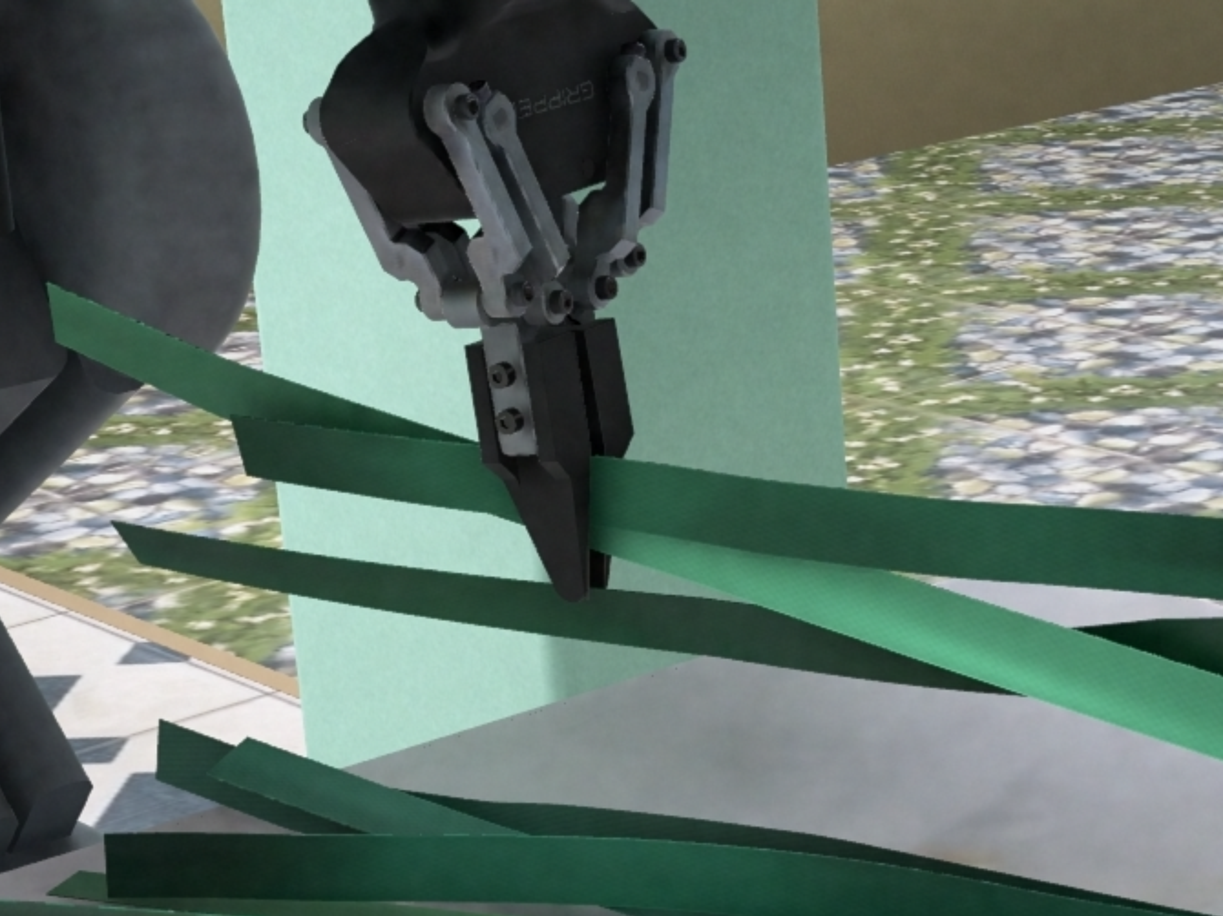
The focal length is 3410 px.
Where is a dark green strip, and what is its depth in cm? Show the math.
Location: (1023, 546)
Edges: (1006, 581), (1014, 503)
Apparent span = sqrt((1014 - 1006)^2 + (581 - 503)^2) = 78 px
True span: about 1.6 cm
Depth = focal length * true span / apparent span = 3410 * 1.6 / 78 = 69.9 cm
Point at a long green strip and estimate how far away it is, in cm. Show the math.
Location: (1212, 708)
Edges: (1127, 729), (1151, 654)
Apparent span = sqrt((1151 - 1127)^2 + (729 - 654)^2) = 79 px
True span: about 1.6 cm
Depth = focal length * true span / apparent span = 3410 * 1.6 / 79 = 69.1 cm
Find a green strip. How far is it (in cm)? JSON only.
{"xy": [345, 581], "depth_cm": 78.2}
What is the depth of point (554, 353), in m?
0.72
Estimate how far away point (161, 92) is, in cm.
102.9
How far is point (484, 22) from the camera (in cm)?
69.6
